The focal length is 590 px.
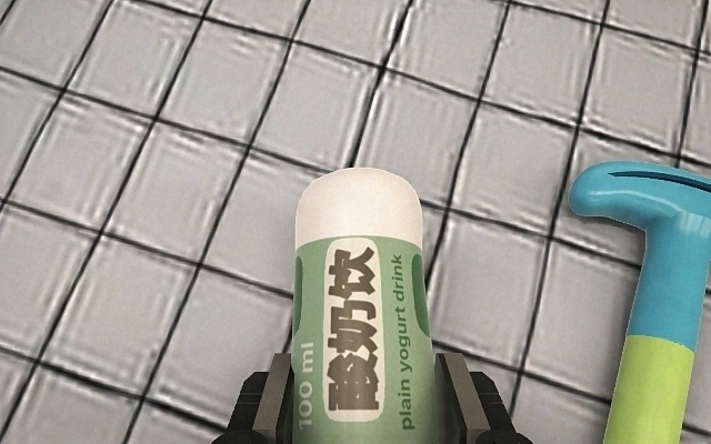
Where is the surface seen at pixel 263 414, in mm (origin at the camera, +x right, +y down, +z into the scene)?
(-20, 43, 131)

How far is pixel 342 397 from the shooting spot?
0.449ft

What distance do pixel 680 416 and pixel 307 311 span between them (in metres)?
0.119

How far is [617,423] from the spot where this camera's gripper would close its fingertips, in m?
0.081

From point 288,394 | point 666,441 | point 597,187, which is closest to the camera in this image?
point 288,394

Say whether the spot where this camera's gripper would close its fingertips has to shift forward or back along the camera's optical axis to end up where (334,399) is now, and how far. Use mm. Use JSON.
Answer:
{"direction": "back", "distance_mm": 22}

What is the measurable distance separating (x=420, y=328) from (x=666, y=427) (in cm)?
8.6

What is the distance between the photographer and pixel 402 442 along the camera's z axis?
135 mm

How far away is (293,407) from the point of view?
0.145m

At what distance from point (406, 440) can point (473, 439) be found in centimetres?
1.7

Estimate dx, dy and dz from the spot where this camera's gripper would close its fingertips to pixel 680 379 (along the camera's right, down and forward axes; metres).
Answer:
(0.096, 0.001, 0.020)

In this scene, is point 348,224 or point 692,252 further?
point 692,252

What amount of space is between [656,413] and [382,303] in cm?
9.6

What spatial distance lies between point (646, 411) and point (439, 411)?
6.8 centimetres

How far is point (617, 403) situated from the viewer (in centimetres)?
18.4

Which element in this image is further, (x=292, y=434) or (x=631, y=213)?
(x=631, y=213)

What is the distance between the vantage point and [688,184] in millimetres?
198

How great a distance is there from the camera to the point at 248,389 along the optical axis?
0.489 feet

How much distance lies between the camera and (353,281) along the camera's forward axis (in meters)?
0.146

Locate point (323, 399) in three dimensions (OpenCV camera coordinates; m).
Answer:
(-0.007, 0.042, 0.138)

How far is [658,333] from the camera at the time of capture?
184mm

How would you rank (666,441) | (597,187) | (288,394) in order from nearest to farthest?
(288,394) → (666,441) → (597,187)

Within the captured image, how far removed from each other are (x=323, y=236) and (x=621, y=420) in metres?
0.109

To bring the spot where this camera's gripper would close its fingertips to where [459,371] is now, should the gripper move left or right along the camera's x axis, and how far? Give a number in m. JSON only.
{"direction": "right", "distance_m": 0.023}

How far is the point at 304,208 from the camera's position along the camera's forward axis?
160mm

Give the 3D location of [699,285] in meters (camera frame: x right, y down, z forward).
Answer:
(0.111, 0.021, 0.189)

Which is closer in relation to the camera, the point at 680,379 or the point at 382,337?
the point at 382,337
